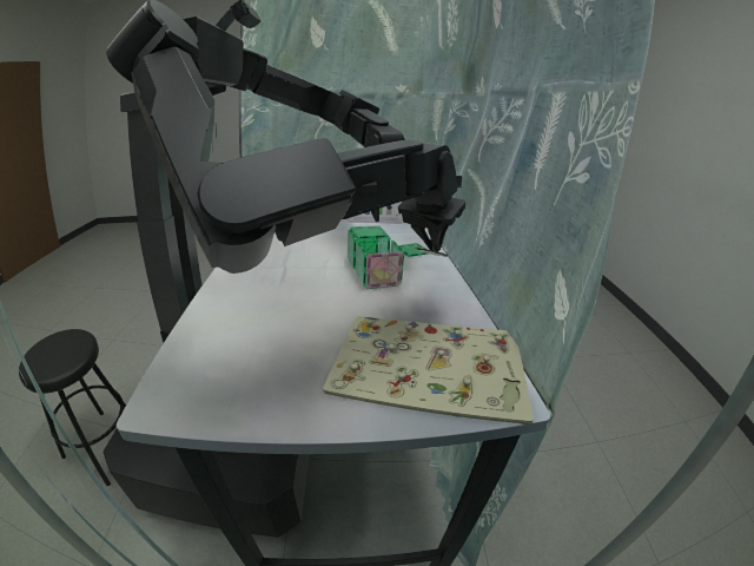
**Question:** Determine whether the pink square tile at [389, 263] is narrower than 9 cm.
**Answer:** yep

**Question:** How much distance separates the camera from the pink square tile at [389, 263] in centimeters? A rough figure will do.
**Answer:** 75 cm

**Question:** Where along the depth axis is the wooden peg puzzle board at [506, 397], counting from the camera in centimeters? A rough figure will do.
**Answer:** 48 cm

